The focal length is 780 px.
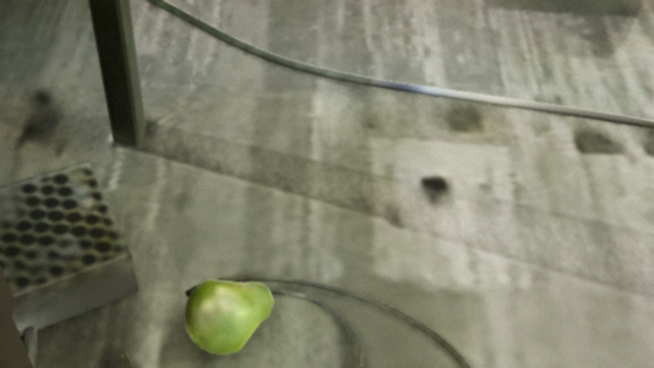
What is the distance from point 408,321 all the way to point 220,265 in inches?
7.85

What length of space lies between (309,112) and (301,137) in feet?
0.142

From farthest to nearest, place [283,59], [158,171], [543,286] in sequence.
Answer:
[283,59], [158,171], [543,286]

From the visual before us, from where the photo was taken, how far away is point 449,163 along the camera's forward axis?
0.921 meters

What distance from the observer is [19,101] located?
36.72 inches

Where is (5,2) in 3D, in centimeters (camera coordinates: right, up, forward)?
(-43.3, 24.5, 105.2)

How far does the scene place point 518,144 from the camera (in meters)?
0.949

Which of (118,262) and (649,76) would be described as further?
(649,76)

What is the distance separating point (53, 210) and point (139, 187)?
0.127 m

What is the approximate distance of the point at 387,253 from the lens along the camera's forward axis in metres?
0.828

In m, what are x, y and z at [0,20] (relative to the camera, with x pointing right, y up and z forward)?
(-0.429, 0.214, 1.026)

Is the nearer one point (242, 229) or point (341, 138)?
point (242, 229)

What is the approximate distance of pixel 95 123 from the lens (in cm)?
91.9

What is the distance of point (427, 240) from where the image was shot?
84.3 centimetres

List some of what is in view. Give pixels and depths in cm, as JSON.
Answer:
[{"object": "pear", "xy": [226, 317], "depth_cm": 68.8}]

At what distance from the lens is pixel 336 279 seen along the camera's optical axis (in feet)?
2.629

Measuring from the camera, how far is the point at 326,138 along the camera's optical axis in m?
0.931

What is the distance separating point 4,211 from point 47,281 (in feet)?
0.316
